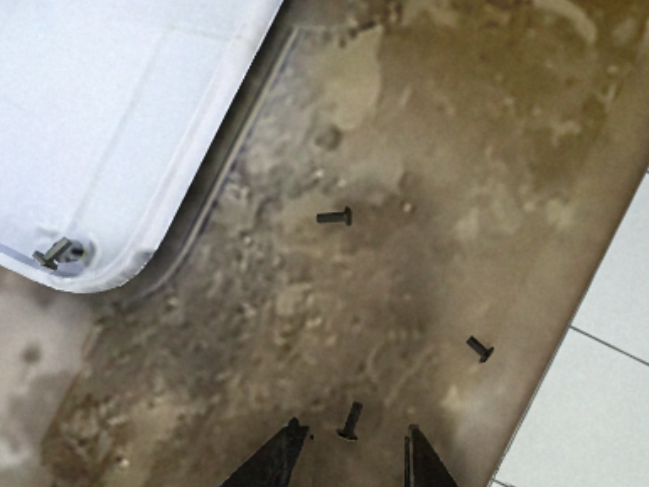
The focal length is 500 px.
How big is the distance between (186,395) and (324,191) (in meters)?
0.048

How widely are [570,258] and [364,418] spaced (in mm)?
51

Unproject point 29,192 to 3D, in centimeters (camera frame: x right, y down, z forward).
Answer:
(-5.1, -0.9, 9.8)

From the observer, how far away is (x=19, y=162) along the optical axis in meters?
0.098

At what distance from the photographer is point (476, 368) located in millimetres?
95

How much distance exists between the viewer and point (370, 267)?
9.7 cm

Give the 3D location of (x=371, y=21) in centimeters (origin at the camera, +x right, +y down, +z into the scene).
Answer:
(1.0, -4.3, 9.4)

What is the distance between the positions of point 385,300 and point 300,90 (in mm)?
44

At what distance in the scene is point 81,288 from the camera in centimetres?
9.6

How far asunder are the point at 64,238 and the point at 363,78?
0.196 feet

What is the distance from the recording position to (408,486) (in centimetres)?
7.3

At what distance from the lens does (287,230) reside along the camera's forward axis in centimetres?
9.9

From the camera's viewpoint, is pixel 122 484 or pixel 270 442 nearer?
pixel 270 442

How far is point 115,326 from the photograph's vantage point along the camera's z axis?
106 mm

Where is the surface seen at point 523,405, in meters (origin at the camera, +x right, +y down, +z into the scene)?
(0.040, 0.032, 0.095)

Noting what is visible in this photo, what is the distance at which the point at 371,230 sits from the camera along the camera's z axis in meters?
0.097

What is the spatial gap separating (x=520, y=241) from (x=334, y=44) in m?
0.053

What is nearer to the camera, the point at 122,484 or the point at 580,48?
the point at 580,48

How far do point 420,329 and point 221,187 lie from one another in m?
0.048

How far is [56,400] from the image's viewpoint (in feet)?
0.357
